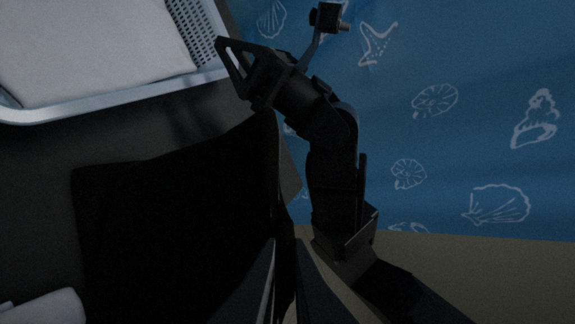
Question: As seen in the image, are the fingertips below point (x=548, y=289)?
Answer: no

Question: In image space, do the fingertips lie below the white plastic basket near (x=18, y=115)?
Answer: yes

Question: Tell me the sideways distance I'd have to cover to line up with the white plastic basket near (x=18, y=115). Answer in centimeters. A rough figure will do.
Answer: 26 cm to the left

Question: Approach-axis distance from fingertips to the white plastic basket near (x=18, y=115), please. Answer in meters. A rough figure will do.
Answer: 0.13 m

